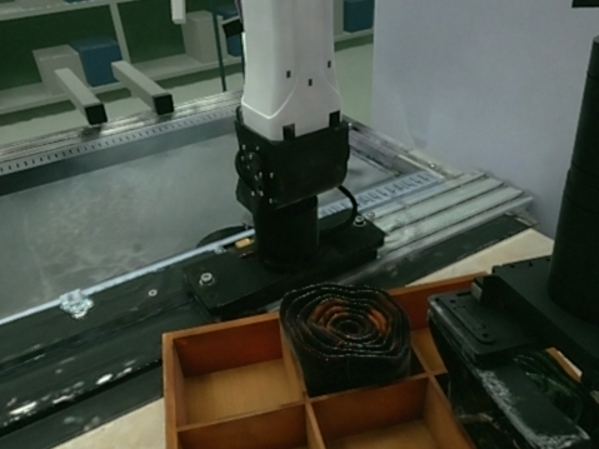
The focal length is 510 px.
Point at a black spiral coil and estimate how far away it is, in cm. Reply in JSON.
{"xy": [373, 349], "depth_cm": 32.9}
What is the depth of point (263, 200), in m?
0.42
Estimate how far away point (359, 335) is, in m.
0.35
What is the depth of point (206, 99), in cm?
97.2
